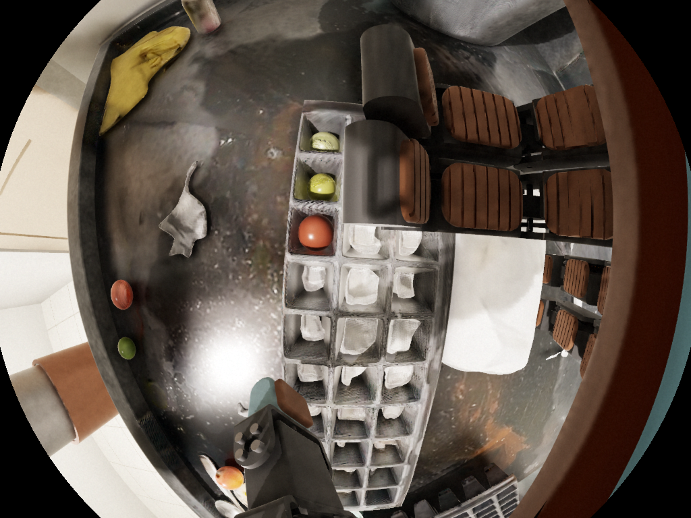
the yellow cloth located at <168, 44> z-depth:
5.3 inches.
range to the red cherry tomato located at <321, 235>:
4.9 inches.
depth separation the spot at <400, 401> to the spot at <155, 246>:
1.2 inches.
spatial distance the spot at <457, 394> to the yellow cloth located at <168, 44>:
17.0 inches.
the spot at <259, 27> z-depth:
6.1 inches.
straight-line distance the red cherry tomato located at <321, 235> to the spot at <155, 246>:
5.5 inches.
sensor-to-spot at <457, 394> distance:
6.4 inches.
